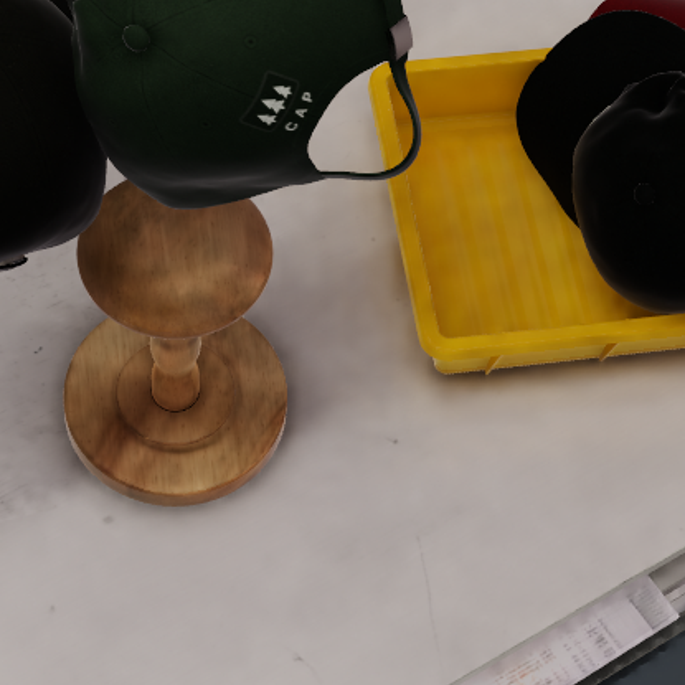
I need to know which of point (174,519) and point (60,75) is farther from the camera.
Point (174,519).

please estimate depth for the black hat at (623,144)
The black hat at (623,144) sits about 146 cm away.

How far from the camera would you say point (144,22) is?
About 110 cm.

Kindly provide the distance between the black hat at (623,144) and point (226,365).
Around 31 cm.

